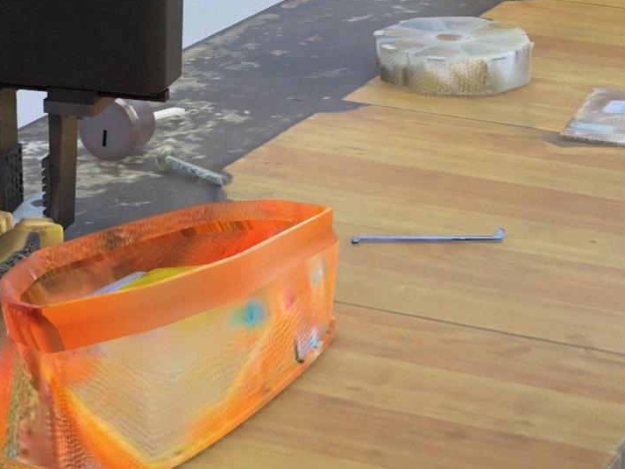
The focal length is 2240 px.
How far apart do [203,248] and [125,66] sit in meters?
0.093

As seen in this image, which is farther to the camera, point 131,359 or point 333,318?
point 333,318

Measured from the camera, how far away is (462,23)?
56.26 inches

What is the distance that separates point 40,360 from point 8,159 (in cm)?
26.5

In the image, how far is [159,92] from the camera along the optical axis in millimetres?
1049

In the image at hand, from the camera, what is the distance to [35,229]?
105.9cm

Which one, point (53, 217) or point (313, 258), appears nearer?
point (313, 258)

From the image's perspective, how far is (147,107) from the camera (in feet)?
4.060

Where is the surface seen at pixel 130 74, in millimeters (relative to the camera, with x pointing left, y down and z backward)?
(85, -74, -1041)

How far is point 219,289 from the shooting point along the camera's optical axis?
0.900 meters

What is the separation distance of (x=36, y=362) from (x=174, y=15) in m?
0.257

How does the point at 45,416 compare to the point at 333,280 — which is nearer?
the point at 45,416

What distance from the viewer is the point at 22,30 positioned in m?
1.048

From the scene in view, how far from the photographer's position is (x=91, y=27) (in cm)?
103.8

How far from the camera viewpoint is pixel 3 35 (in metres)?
1.051

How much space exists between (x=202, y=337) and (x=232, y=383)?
0.090 ft

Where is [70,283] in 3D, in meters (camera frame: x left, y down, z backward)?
(0.108, 0.022, -0.999)
